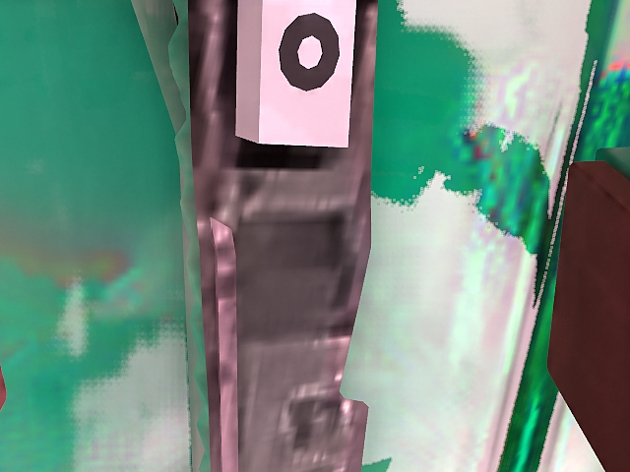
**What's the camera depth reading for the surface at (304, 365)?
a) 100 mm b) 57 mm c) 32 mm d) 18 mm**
a) 100 mm

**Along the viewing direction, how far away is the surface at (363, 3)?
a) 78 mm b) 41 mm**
a) 78 mm

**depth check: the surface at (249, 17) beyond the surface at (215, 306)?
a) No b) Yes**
a) No

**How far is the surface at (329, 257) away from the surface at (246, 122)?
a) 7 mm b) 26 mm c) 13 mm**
b) 26 mm

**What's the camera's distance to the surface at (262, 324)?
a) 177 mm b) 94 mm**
b) 94 mm

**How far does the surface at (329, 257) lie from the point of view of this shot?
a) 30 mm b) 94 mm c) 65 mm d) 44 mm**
b) 94 mm

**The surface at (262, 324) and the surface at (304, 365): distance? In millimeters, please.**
10 mm

